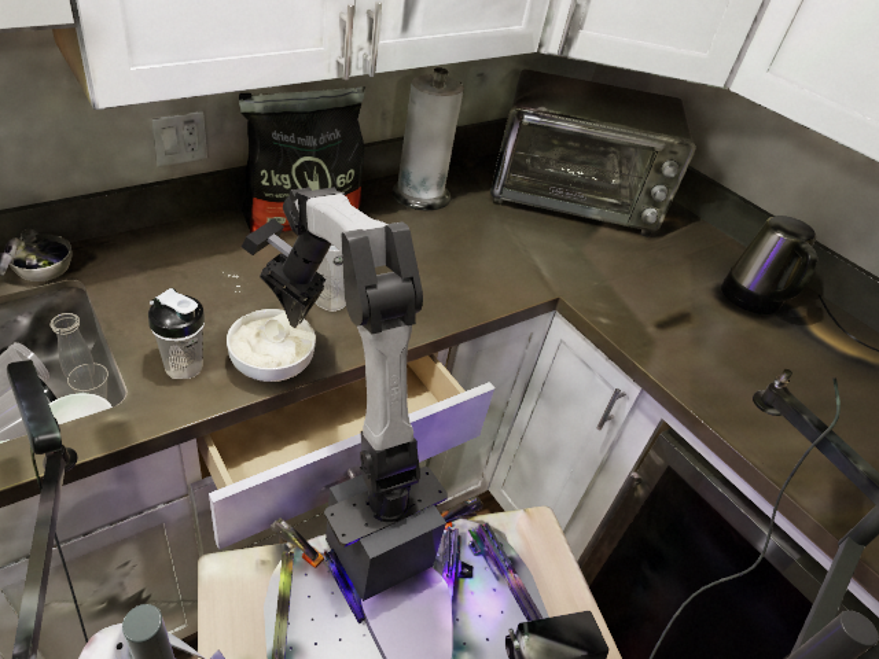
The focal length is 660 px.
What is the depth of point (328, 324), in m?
1.375
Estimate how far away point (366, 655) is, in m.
1.053
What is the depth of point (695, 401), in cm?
131.0
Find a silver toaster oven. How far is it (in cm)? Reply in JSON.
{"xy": [603, 142], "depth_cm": 160.8}
